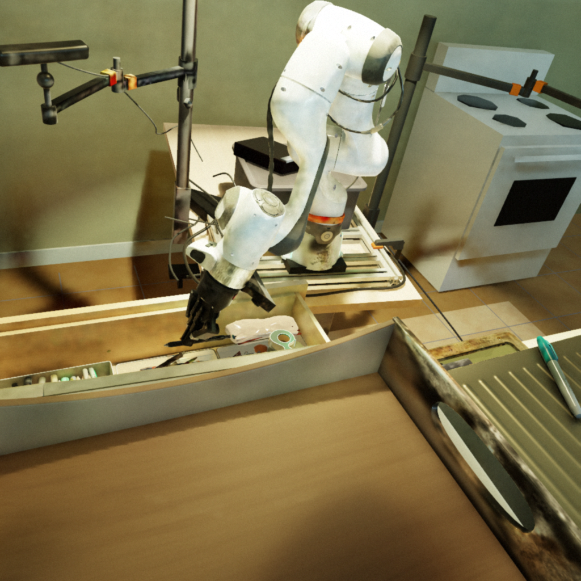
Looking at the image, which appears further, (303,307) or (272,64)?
(272,64)

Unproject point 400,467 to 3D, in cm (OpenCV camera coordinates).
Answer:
(11.2, 17.9, 54.5)

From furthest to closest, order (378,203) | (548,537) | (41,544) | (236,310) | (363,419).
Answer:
(378,203) > (236,310) > (363,419) > (548,537) > (41,544)

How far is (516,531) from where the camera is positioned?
48.5 centimetres

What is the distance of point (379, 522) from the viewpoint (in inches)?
19.41

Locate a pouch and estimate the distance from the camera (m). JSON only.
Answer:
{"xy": [259, 331], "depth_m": 1.325}

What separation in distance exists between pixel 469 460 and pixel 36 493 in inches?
16.68

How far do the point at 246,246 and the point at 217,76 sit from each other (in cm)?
173.5

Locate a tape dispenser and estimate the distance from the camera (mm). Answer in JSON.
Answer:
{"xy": [282, 337], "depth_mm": 1328}

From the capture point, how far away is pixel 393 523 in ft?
1.622

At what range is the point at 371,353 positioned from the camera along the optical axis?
2.086 feet

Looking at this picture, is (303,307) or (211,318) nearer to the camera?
(211,318)

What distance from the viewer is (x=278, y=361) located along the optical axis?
0.586 metres

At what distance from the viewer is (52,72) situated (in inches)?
85.25

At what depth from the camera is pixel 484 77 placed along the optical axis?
1.609 meters

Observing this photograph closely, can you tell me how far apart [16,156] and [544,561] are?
8.033ft

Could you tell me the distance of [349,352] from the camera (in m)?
0.621

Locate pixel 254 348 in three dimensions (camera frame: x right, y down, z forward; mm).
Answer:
(-89, 142, 1333)

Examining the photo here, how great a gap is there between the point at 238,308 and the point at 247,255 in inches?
13.96
